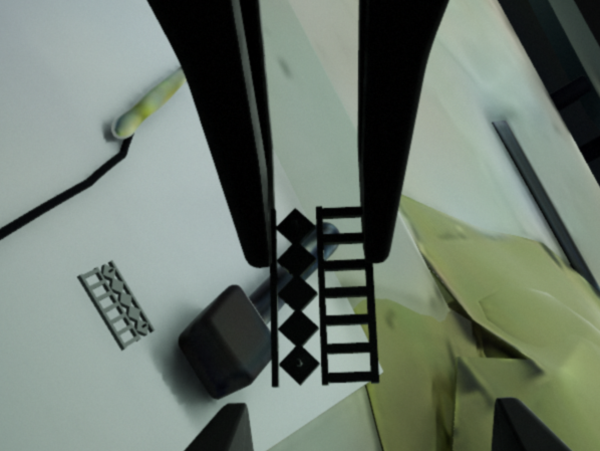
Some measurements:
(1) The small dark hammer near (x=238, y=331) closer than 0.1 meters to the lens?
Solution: No
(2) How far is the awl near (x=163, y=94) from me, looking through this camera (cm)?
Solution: 32.0 centimeters
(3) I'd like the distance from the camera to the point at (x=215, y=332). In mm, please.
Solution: 260 millimeters
